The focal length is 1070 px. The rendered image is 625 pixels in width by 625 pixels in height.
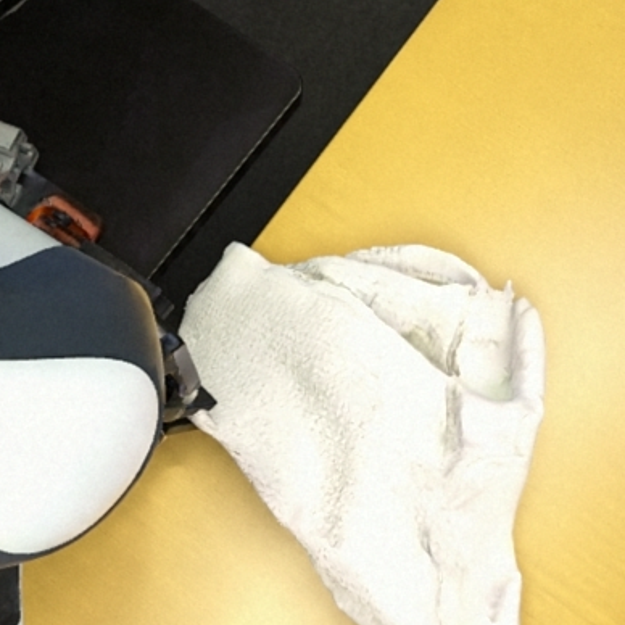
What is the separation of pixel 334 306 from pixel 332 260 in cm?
3.8

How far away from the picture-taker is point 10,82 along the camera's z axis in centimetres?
70.7

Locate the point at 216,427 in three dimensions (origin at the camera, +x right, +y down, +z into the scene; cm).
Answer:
(-5.4, 6.5, 60.7)

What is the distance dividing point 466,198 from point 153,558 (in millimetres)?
291

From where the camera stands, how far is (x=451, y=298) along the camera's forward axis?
2.029 ft

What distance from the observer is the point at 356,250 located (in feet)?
2.123

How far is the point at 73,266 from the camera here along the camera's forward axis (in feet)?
0.969

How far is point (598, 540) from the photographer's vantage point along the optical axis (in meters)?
0.617

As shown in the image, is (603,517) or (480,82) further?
(480,82)

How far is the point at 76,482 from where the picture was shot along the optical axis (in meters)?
0.294

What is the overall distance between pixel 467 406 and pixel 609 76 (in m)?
0.258

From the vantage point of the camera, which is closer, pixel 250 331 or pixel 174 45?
pixel 250 331

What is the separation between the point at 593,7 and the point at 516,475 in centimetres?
32.4

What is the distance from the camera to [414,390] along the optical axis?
1.935 ft

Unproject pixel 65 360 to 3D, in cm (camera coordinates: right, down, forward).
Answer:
(-6.4, 1.2, 28.0)

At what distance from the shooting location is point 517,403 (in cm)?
59.5

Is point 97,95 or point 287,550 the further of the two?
point 97,95

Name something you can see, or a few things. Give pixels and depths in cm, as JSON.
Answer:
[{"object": "white cloth", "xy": [416, 459], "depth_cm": 58.8}]
